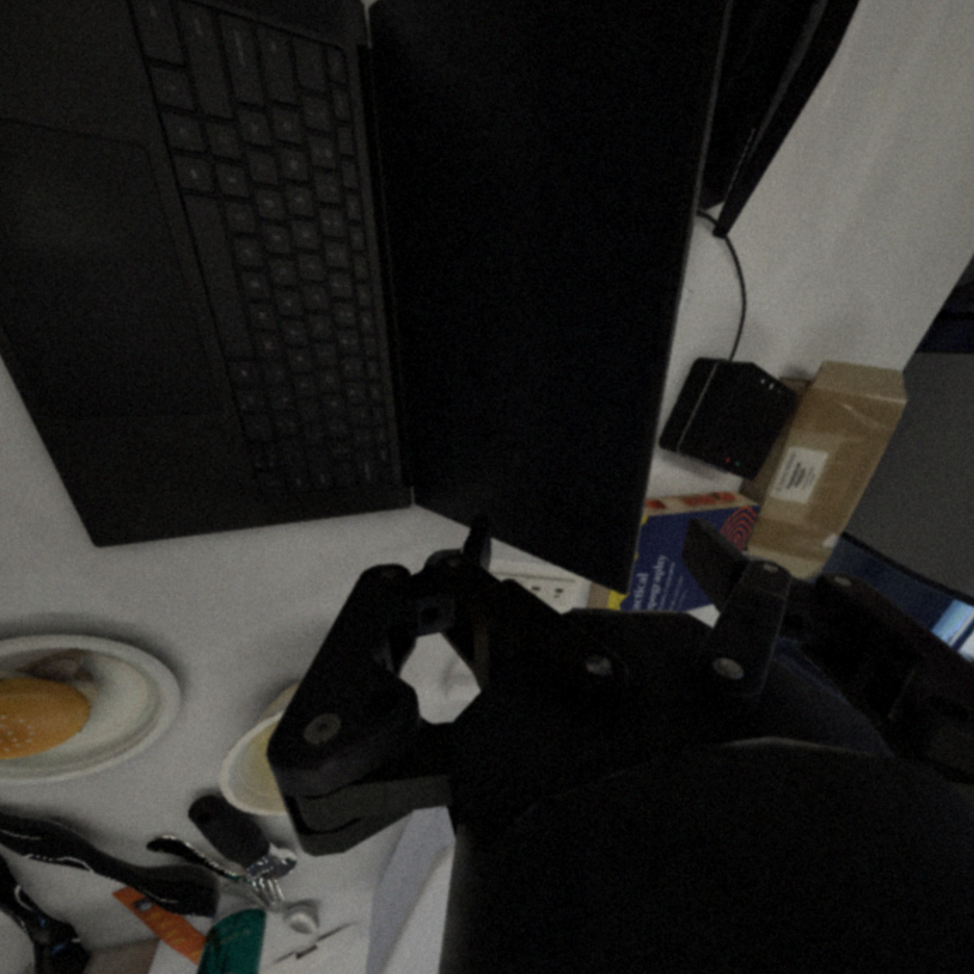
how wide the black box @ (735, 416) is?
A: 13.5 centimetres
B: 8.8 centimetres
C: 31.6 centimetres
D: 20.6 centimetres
A
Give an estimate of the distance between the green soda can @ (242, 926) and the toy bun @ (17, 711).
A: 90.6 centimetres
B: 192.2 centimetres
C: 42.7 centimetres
C
